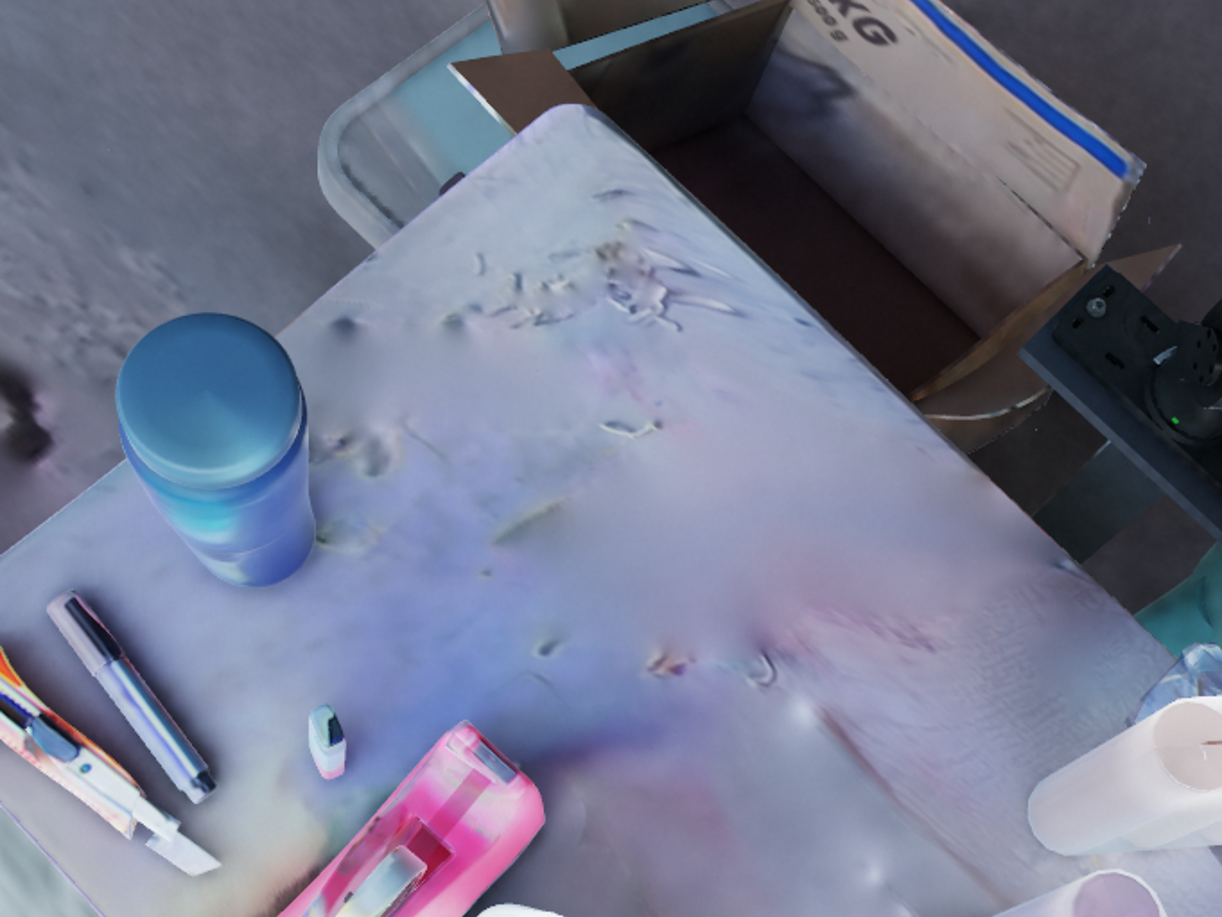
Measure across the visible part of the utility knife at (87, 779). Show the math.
Real span ~ 2.7 cm
Edges: (73, 794), (110, 757)
Apparent span = sqrt((110 - 73)**2 + (794 - 757)**2) = 52 px
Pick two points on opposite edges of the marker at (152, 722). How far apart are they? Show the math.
Real span ~ 9.6 cm
Edges: (107, 662), (207, 796)
Apparent span = sqrt((207 - 107)**2 + (796 - 662)**2) = 167 px
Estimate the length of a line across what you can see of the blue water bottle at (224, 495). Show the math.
Real span ~ 8.1 cm
Edges: (158, 509), (308, 478)
Apparent span = sqrt((308 - 158)**2 + (509 - 478)**2) = 153 px
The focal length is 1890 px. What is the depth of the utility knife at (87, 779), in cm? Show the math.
Distance from the camera = focal length * real span / apparent span = 1890 * 2.7 / 52 = 98.1 cm
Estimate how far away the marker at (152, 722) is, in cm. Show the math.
Distance from the camera = focal length * real span / apparent span = 1890 * 9.6 / 167 = 108.6 cm
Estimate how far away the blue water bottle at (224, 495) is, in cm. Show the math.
Distance from the camera = focal length * real span / apparent span = 1890 * 8.1 / 153 = 100.1 cm
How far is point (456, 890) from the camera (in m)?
1.02
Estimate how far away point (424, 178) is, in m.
1.74
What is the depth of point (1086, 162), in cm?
152.7
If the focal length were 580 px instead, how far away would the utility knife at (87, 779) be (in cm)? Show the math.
Distance from the camera = focal length * real span / apparent span = 580 * 2.7 / 52 = 30.1 cm
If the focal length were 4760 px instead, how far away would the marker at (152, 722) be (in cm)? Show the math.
Distance from the camera = focal length * real span / apparent span = 4760 * 9.6 / 167 = 273.6 cm
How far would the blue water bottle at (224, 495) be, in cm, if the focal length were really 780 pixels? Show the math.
Distance from the camera = focal length * real span / apparent span = 780 * 8.1 / 153 = 41.3 cm
